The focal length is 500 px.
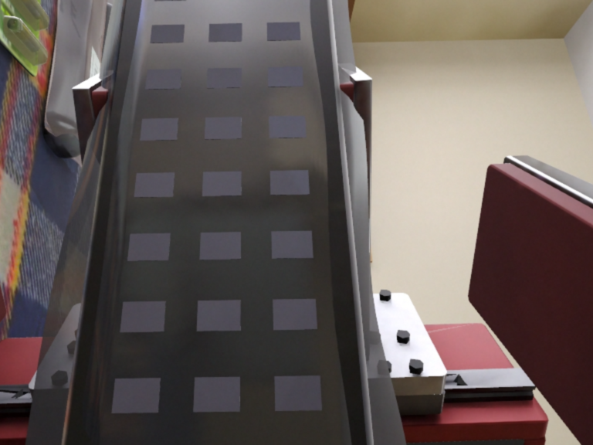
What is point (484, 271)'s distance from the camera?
3.10 inches

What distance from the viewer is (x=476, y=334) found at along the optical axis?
16.6cm

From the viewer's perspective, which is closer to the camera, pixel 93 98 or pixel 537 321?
pixel 537 321

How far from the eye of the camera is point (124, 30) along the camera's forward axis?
10.5 centimetres

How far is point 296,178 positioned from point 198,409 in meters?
0.04

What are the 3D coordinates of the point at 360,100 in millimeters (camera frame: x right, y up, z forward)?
(13, 25, 104)

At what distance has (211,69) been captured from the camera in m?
0.10

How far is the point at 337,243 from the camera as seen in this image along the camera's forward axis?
0.286 feet

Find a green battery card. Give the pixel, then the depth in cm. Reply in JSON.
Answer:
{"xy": [17, 33], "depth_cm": 25.6}

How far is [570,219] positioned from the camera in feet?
0.19

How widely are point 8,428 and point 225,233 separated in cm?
9.1

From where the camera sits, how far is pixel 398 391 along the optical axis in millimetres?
129

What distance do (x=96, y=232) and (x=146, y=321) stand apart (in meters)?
0.02

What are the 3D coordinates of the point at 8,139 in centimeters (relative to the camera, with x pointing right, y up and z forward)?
(-15.6, 4.5, 26.2)

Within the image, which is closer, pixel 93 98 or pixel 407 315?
pixel 93 98

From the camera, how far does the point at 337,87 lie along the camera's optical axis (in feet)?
0.34

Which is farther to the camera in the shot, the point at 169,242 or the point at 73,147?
the point at 73,147

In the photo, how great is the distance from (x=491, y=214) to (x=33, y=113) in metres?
0.29
